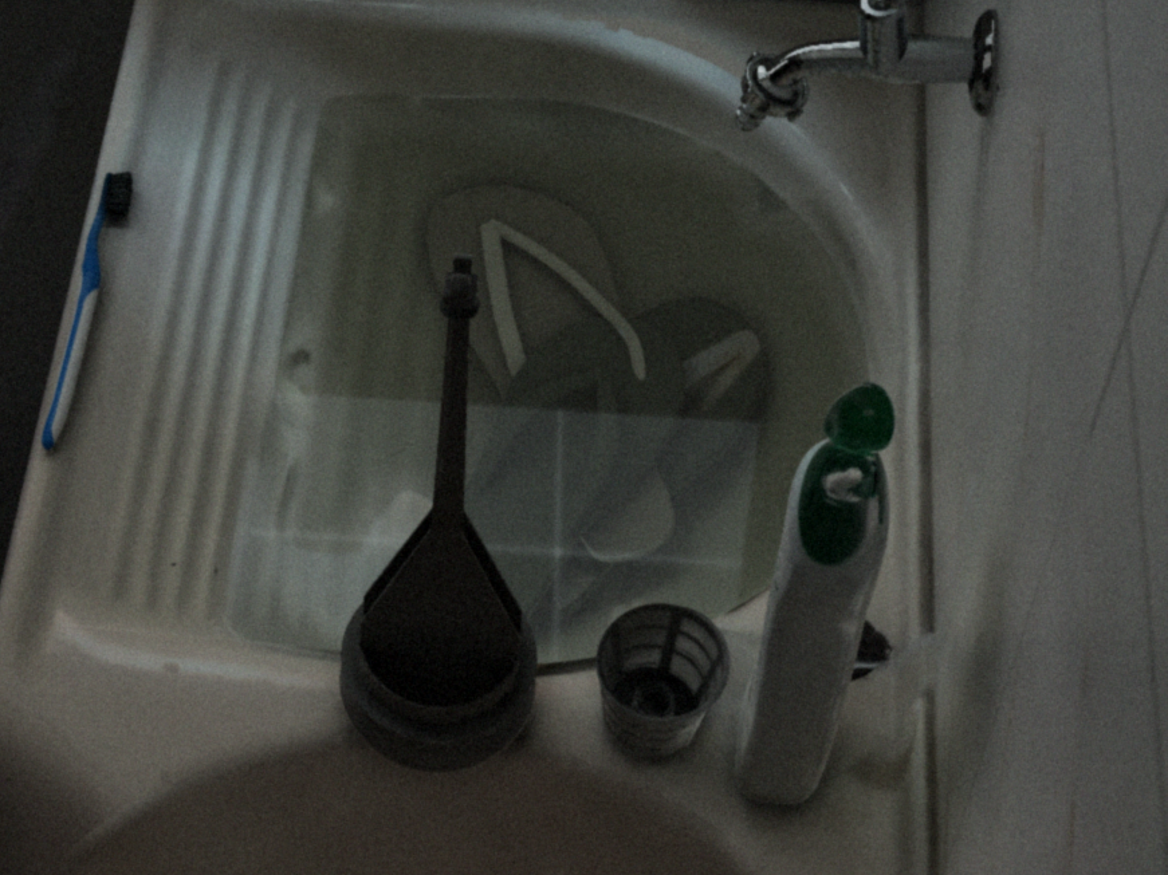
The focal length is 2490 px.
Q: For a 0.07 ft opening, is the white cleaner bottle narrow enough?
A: no
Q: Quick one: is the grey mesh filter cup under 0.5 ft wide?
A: yes
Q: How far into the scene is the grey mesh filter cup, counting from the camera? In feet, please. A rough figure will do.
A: roughly 4 ft
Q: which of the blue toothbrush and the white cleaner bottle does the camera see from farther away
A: the blue toothbrush
